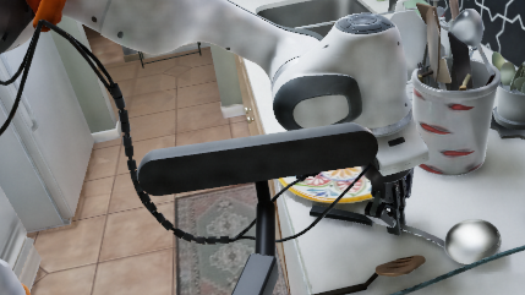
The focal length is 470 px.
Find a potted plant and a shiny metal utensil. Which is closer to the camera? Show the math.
Potted plant: at (510, 107), depth: about 91.5 cm
Shiny metal utensil: at (469, 34), depth: about 73.8 cm
Depths: 73.8 < 91.5
Answer: shiny metal utensil
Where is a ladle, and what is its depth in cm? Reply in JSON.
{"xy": [463, 236], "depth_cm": 69.0}
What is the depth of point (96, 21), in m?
0.514
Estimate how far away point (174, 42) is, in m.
0.549
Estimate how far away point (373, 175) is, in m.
0.667
